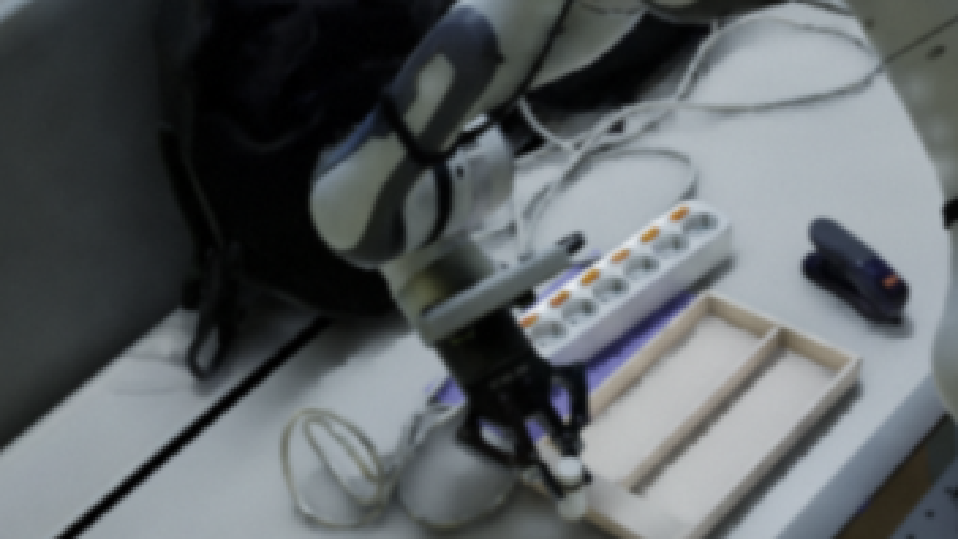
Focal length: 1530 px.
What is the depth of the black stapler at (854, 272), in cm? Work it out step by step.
True size ~ 11.4 cm
Opposite edges: (811, 242), (903, 307)
Size in pixels = sqrt((903 - 811)**2 + (307 - 242)**2) = 113 px
Depth = focal length * true size / size in pixels = 1530 * 11.4 / 113 = 154.4 cm
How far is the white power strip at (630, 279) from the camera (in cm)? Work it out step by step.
True size ~ 8.1 cm
Opposite edges: (609, 250), (653, 311)
Size in pixels = sqrt((653 - 609)**2 + (311 - 250)**2) = 75 px
Depth = focal length * true size / size in pixels = 1530 * 8.1 / 75 = 165.2 cm
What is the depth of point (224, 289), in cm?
163.1
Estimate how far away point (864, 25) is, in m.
0.903
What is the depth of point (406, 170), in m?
1.161
